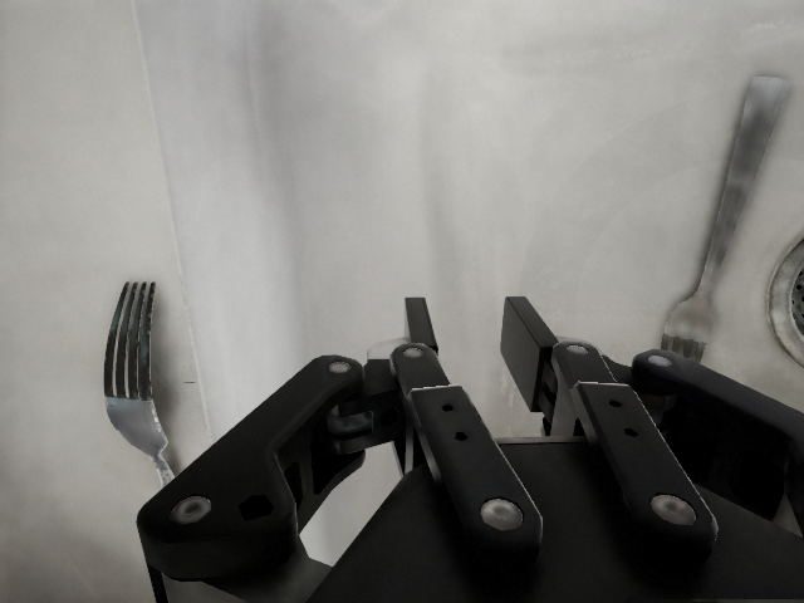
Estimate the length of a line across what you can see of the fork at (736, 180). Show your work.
Actual size ≈ 15.7 cm
Edges: (684, 339), (771, 76)
Size in pixels = √((771 - 684)² + (339 - 76)²) = 277 px
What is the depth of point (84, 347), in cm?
23.7
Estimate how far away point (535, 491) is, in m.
0.087
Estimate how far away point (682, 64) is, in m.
0.294
